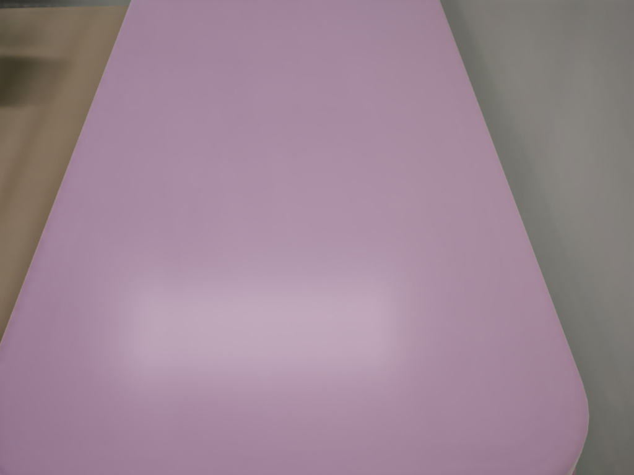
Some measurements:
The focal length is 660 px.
> Determine the additional camera distance of point (x=132, y=28) over point (x=55, y=318). Use inches.
about 2.7 inches
> What distance is point (x=226, y=363) from the camera at? Use inches.
about 3.8 inches
> depth from camera for point (x=446, y=188)
Use inches.
about 4.9 inches
